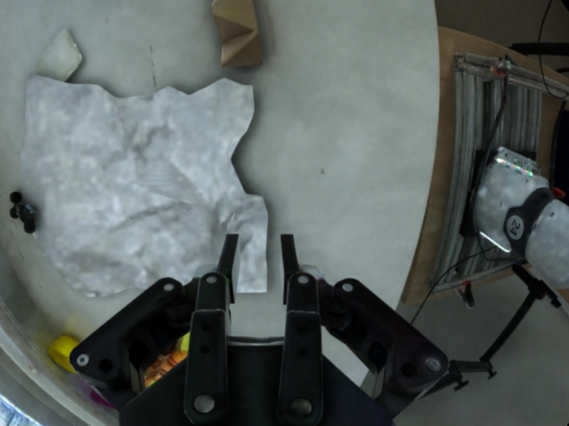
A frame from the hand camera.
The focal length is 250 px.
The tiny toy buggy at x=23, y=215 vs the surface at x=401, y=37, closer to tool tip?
the surface at x=401, y=37
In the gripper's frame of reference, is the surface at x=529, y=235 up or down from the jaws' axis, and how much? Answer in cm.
3.9 cm down
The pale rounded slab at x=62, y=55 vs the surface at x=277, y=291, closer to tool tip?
the surface at x=277, y=291
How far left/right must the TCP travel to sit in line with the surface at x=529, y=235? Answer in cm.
38.2 cm right
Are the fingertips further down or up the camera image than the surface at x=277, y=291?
up
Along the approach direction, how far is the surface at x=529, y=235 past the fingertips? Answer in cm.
5.9 cm
